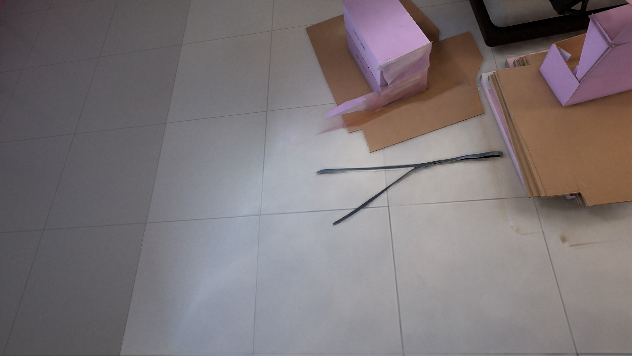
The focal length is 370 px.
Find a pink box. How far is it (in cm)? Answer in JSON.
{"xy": [395, 45], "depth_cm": 109.0}
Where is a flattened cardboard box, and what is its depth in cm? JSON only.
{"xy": [565, 145], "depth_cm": 99.8}
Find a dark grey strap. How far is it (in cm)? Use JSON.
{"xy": [345, 217], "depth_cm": 111.1}
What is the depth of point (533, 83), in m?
1.095
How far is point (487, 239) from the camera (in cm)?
101.4
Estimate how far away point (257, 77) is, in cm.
142.1
